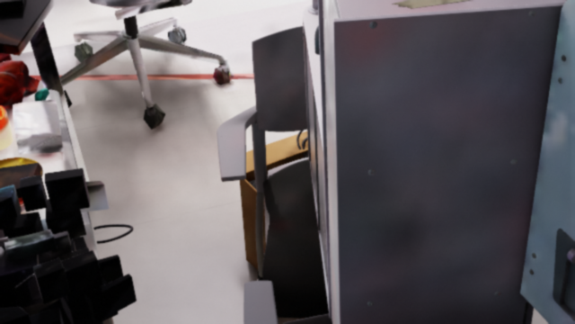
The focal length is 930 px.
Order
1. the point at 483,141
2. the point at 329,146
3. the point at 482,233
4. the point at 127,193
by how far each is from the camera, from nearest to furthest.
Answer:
the point at 483,141 < the point at 482,233 < the point at 329,146 < the point at 127,193

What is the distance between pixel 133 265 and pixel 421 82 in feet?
5.522

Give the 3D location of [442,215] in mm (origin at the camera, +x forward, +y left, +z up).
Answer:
(1300, -217, -75)

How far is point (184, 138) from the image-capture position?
321.1 cm

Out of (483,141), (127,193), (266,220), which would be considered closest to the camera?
(483,141)

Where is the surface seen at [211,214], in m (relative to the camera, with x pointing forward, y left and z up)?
(2.856, 0.234, -0.162)

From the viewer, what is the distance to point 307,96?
2.051 m

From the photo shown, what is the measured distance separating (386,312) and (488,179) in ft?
0.914

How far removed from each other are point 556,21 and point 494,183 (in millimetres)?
250

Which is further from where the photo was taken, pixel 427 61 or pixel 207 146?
pixel 207 146

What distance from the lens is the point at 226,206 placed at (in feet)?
9.466

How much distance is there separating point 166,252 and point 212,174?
396mm

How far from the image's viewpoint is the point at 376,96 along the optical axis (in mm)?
1176

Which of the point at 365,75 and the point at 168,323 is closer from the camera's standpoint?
the point at 365,75

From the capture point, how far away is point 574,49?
1.110m

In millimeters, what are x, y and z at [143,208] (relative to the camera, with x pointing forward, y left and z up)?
(2901, 451, -145)

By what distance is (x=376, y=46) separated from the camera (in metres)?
1.132

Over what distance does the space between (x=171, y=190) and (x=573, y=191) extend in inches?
75.83

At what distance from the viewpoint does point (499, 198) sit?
128.8cm

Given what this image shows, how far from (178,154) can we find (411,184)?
1946mm

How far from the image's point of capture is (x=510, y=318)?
143.2 cm

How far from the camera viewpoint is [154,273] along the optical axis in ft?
8.701

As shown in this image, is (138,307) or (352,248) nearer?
(352,248)
